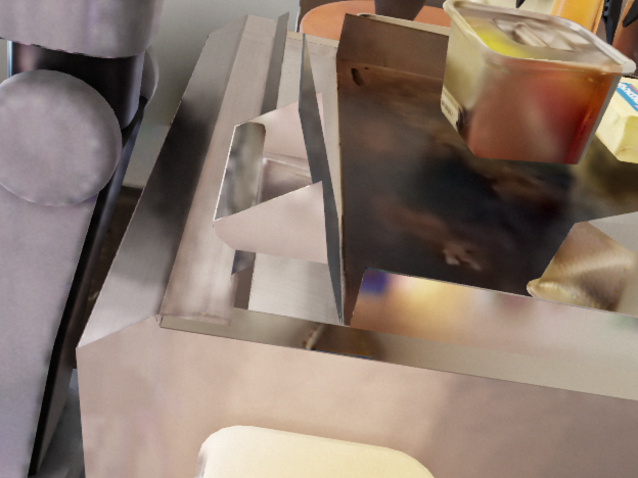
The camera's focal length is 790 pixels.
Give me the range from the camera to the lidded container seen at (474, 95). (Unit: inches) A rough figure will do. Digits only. 30
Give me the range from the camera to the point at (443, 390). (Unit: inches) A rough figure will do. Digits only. 19
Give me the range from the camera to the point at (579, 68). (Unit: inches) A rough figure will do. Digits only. 29
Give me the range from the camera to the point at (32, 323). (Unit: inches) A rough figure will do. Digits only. 38
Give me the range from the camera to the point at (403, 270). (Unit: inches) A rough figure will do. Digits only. 23
